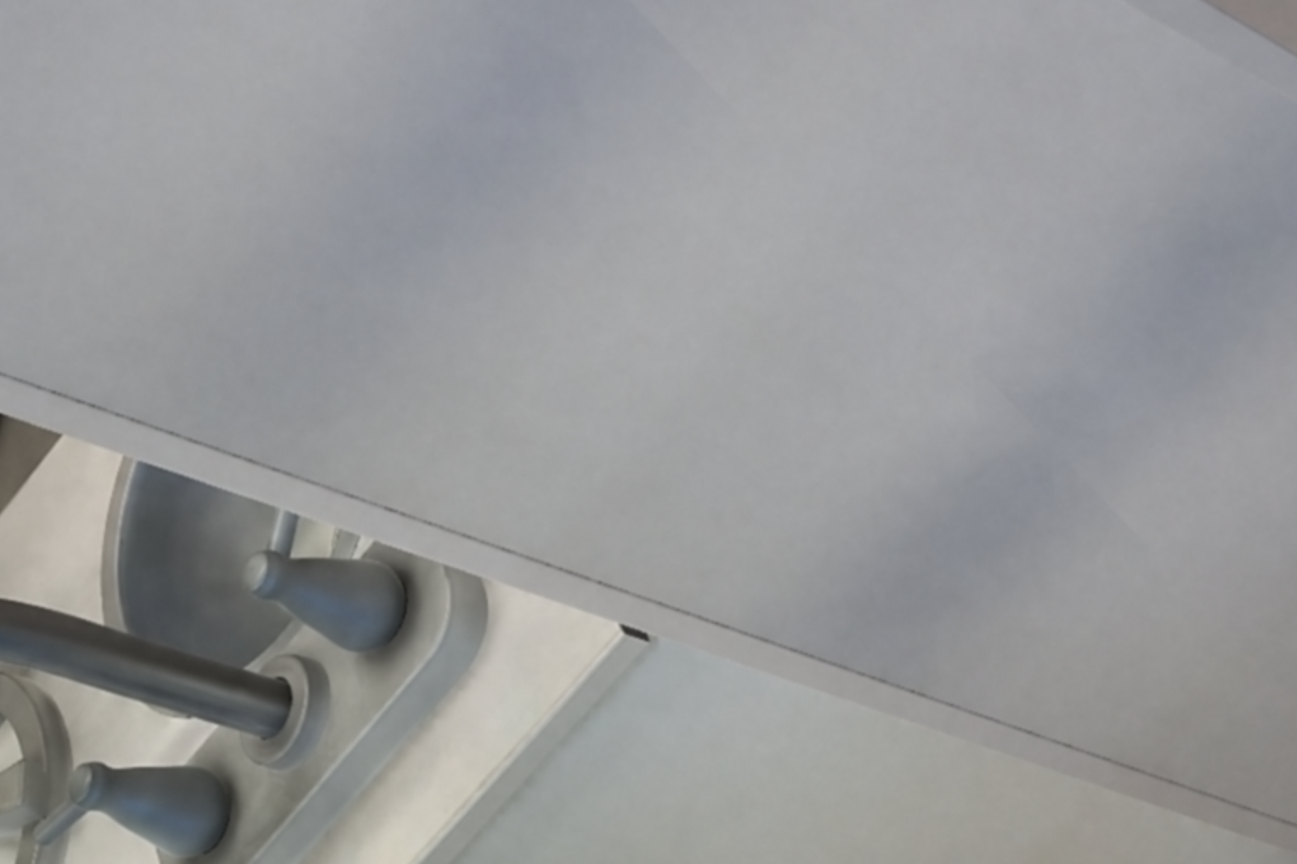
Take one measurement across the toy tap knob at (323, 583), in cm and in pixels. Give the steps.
Physical span: about 5.1 cm
Edge pixels: (265, 550), (399, 627)
Span in pixels = sqrt((399 - 265)^2 + (627 - 550)^2) = 155 px
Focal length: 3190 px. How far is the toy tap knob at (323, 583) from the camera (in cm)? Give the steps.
Depth = focal length * physical span / span in pixels = 3190 * 5.1 / 155 = 105.0 cm
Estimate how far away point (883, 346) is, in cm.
91.3
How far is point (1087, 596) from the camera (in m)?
1.021
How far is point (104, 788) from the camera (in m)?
1.016
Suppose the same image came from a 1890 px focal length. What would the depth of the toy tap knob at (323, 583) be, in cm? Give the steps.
Depth = focal length * physical span / span in pixels = 1890 * 5.1 / 155 = 62.2 cm
